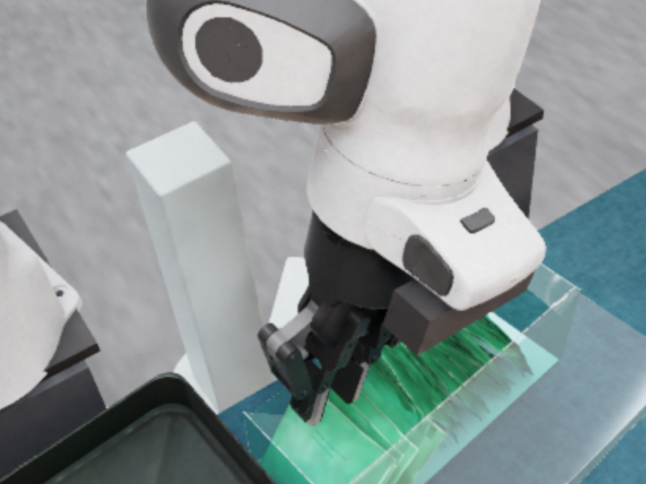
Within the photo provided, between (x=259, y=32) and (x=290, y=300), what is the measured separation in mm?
1119

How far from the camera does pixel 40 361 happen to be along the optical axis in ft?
2.60

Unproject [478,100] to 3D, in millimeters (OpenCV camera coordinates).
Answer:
(71, -65, 435)

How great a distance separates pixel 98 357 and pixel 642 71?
1.35 m

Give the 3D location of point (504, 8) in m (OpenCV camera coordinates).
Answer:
(0.078, -0.100, 0.407)

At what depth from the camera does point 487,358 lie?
2.323ft

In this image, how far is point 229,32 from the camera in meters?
0.42

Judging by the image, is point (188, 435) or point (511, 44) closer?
point (511, 44)

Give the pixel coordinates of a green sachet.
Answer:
[380,418]

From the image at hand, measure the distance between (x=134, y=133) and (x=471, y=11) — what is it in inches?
71.54

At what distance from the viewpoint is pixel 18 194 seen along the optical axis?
6.681 feet

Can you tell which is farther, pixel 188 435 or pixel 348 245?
pixel 188 435

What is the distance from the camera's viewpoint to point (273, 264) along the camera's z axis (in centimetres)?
184.1

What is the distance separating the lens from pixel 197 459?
0.73 meters

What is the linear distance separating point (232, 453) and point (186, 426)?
50 millimetres

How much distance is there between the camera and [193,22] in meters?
0.42

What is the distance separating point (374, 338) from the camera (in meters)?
0.59

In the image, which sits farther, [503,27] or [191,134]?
[191,134]
